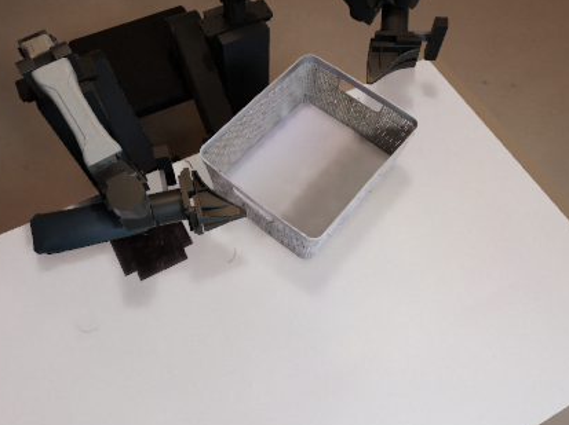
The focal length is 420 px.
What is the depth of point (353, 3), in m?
0.905
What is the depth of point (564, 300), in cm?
79.0
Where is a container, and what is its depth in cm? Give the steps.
Position in the image: (323, 178)
Edge pixels: (252, 99), (366, 197)
Apparent span = √((366 − 252)² + (197 − 99)²) = 150 px
Real span ≈ 29.2 cm
Distance from the camera = focal length × real span / apparent span = 420 × 29.2 / 150 = 81.8 cm
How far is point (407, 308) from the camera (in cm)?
78.4
